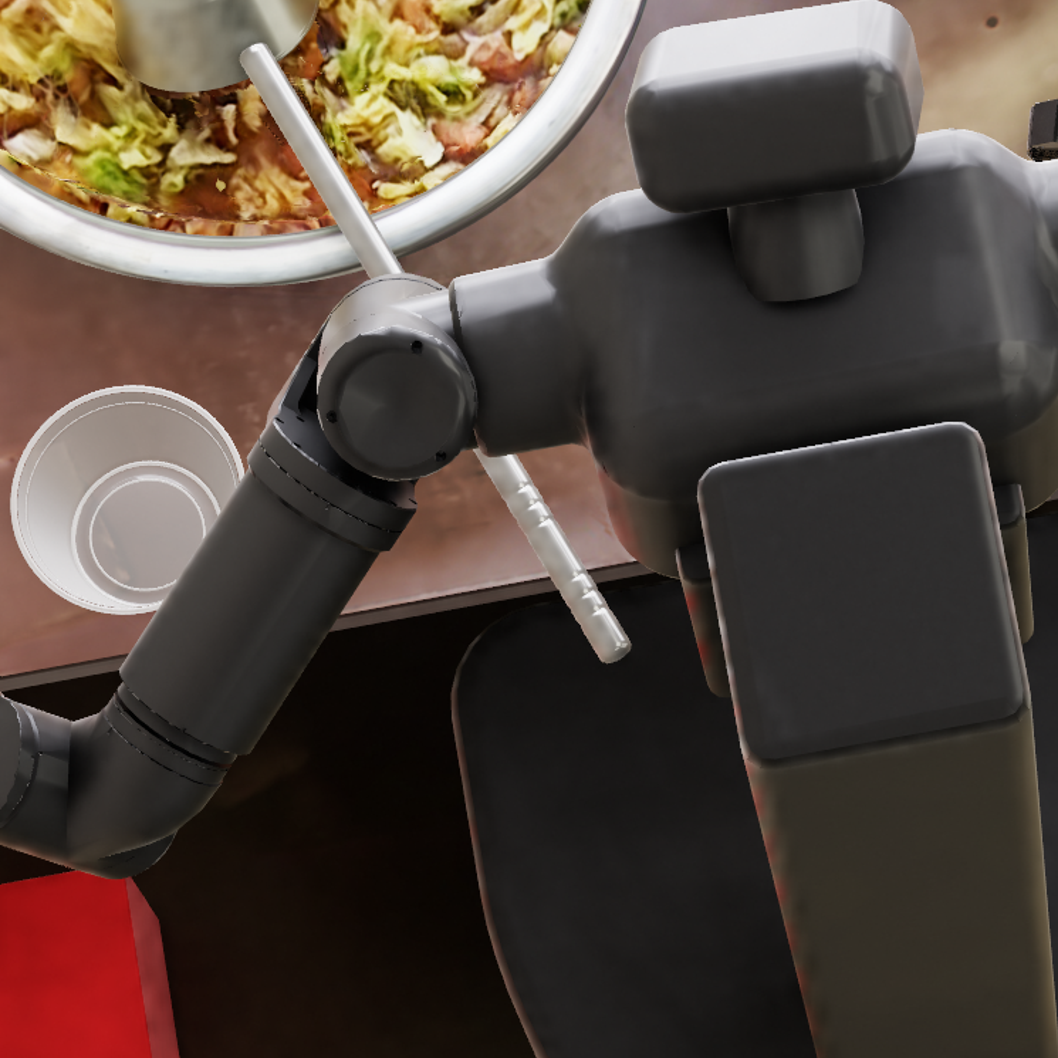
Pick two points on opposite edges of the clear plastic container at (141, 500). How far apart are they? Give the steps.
Physical size ~ 14.4 cm
Opposite edges: (52, 589), (177, 394)
Size in pixels = sqrt((177 - 52)**2 + (589 - 394)**2) = 232 px
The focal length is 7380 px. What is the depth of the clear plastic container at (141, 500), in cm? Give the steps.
Distance = focal length * physical size / size in pixels = 7380 * 14.4 / 232 = 458.1 cm
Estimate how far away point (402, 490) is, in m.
4.01
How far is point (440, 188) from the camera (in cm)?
454.5
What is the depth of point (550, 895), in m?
5.05
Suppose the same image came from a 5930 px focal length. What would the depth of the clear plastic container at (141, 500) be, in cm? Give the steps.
Distance = focal length * physical size / size in pixels = 5930 * 14.4 / 232 = 368.1 cm
